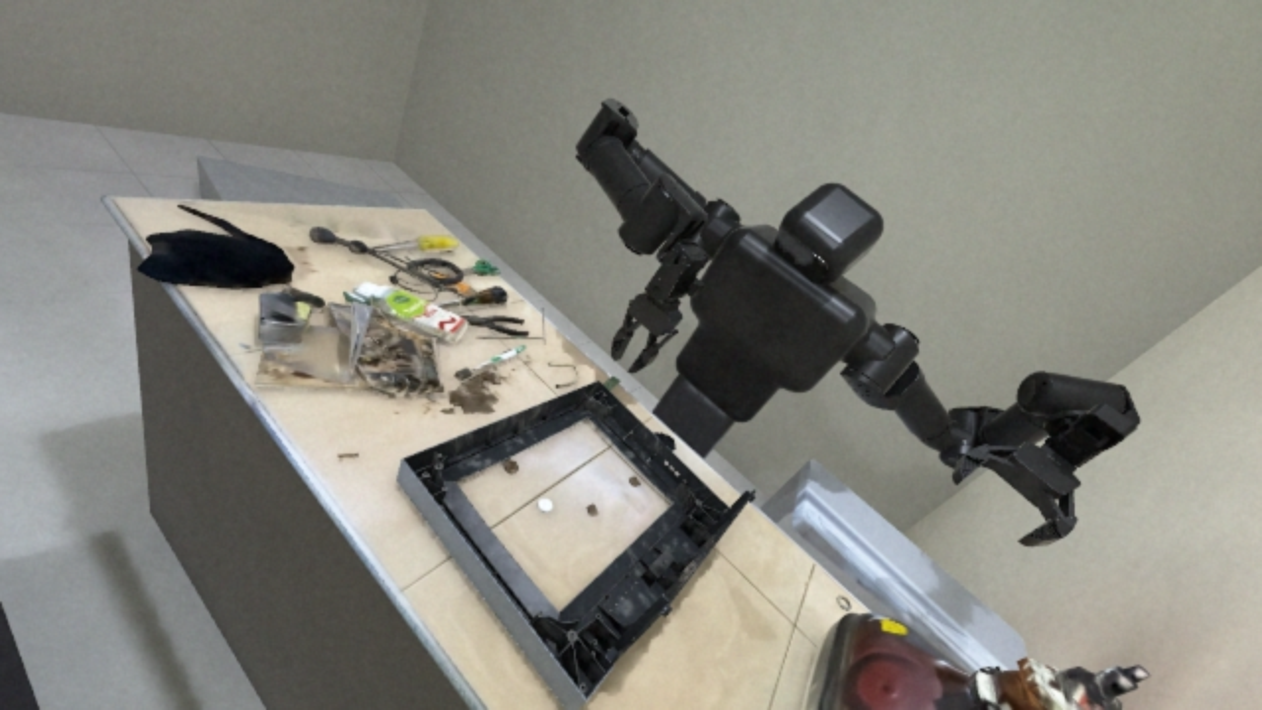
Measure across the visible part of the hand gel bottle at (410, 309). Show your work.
True size ≈ 16.0 cm
Edge pixels: (373, 292), (462, 333)
Apparent size = √((462 - 373)² + (333 - 292)²) = 98 px
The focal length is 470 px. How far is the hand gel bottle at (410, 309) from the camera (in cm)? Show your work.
Distance from the camera = focal length × true size / apparent size = 470 × 16.0 / 98 = 76.7 cm
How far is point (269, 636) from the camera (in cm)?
83.9
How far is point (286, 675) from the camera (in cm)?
83.7
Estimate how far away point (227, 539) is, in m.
0.839
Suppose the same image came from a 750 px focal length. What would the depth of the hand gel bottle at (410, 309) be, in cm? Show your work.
Distance from the camera = focal length × true size / apparent size = 750 × 16.0 / 98 = 122.4 cm
